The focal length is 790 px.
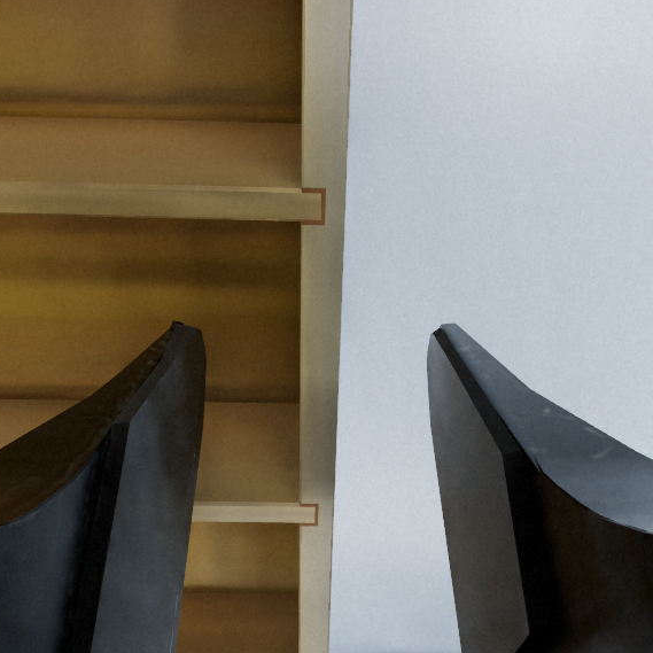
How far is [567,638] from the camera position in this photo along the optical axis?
78 mm

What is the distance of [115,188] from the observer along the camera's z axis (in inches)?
4.89

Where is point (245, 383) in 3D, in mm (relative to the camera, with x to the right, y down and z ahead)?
(-19, 14, 186)

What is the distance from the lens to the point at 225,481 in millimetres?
165

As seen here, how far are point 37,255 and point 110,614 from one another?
0.328 ft

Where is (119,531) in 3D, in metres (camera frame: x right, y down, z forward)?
(-0.024, 0.024, 0.091)

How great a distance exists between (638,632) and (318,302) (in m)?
0.08

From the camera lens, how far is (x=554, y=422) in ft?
0.32

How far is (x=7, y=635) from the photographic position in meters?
0.07

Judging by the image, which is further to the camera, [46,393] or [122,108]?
[46,393]

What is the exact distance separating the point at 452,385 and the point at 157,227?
0.250ft

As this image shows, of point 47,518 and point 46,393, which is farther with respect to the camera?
point 46,393

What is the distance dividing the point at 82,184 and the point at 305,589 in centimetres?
10.0

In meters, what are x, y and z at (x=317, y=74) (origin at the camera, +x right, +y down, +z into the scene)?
(-0.001, -0.037, 0.116)

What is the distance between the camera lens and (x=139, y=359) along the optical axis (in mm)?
124

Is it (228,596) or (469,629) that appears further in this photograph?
(228,596)

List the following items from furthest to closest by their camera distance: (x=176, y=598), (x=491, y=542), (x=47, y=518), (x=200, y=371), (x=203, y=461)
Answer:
(x=203, y=461) > (x=200, y=371) > (x=176, y=598) > (x=491, y=542) > (x=47, y=518)

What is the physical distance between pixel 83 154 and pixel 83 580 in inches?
3.04

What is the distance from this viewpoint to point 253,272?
17.1cm

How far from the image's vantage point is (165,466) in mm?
116

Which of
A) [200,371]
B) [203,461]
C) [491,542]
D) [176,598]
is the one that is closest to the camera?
[491,542]

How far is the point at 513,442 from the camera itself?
3.63 inches

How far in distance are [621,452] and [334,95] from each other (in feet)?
0.21
